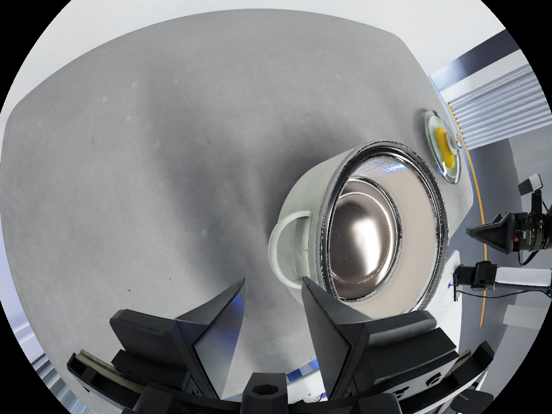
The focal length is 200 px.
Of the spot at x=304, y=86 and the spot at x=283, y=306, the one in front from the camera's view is the spot at x=283, y=306.
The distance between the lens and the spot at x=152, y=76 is 25.4 cm.
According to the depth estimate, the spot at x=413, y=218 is 27.0 cm from the camera.
